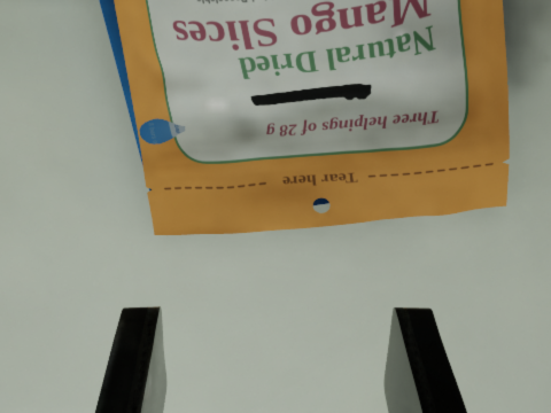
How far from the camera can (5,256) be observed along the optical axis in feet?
1.175

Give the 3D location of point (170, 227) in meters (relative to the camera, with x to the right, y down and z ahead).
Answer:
(-0.044, 0.009, 0.302)

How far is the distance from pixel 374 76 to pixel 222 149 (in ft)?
0.223

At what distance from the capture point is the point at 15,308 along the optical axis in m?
0.369

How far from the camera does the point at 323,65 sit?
10.25 inches

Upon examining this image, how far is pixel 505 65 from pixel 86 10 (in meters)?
0.178

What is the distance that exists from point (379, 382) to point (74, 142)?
0.199 m

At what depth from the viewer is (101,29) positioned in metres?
0.316

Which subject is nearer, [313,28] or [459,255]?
[313,28]

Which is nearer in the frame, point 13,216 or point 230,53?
point 230,53

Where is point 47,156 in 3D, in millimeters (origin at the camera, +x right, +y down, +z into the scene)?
(-109, -24, 338)

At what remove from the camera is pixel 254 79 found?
267 mm

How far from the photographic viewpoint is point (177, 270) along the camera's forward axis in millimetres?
359

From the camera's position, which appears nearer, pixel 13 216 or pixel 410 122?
pixel 410 122

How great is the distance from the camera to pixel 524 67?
0.318m

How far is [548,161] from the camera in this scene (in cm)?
33.3

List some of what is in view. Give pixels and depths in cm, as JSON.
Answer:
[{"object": "blue cardboard carton", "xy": [119, 63], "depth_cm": 28.2}]
